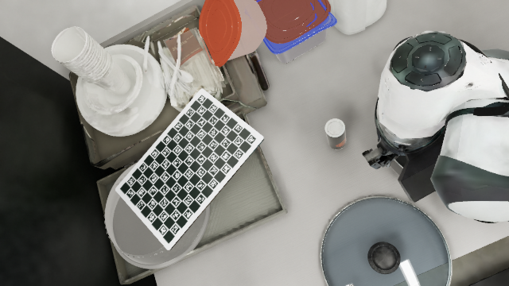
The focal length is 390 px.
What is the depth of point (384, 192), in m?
0.813
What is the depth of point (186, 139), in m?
0.849
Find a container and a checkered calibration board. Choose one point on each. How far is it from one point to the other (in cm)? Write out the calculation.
Container: pixel (252, 38), depth ≈ 86.2 cm
Checkered calibration board: pixel (204, 143), depth ≈ 83.2 cm
Difference across the image ≈ 25.5 cm
Depth difference = 86.2 - 83.2 = 3.0 cm
Straight-line distance = √(difference across the image² + depth difference²) = √(25.5² + 3.0²) = 25.7 cm
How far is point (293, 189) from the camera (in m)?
0.863
